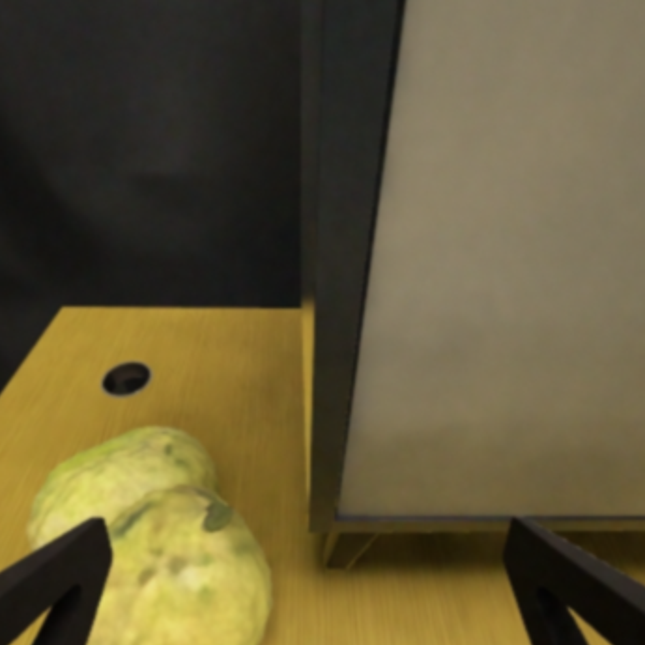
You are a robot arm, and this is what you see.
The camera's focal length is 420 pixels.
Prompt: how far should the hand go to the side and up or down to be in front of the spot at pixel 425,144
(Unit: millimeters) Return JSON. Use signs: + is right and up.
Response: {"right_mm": 30, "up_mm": 90}

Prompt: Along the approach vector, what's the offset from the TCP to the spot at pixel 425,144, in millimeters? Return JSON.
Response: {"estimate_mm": 44}

